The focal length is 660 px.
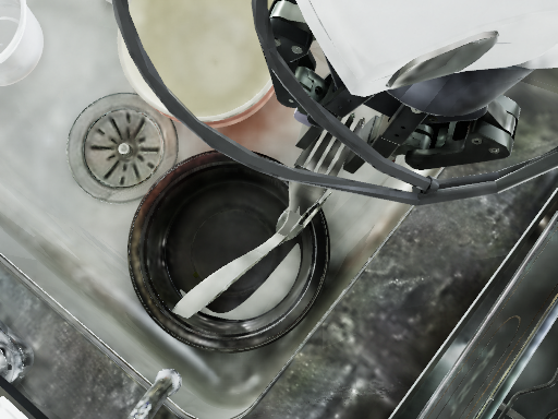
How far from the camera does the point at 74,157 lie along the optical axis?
2.194 ft

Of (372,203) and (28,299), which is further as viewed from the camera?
(372,203)

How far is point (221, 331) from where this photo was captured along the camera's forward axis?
0.603 metres

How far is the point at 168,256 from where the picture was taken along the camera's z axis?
641 millimetres

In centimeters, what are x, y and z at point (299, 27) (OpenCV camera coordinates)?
(0.9, -8.2, 29.6)

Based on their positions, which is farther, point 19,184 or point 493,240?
point 19,184

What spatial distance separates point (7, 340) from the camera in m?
0.477

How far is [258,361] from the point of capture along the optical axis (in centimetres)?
61.8

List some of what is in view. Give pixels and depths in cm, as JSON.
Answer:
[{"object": "sink basket strainer", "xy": [116, 141], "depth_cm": 68.4}, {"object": "small faucet", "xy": [147, 405], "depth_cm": 34.4}, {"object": "utensil", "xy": [206, 292], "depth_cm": 44.6}]

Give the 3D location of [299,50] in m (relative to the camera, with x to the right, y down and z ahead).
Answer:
(0.009, -0.072, 0.296)

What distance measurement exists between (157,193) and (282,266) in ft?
0.453

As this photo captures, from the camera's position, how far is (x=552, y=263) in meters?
0.363

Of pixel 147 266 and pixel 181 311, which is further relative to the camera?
pixel 147 266

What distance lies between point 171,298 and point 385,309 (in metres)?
0.227

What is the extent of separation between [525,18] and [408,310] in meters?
0.328

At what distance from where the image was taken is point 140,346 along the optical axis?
1.928 ft

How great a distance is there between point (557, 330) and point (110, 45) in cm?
49.9

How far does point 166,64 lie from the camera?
63.4cm
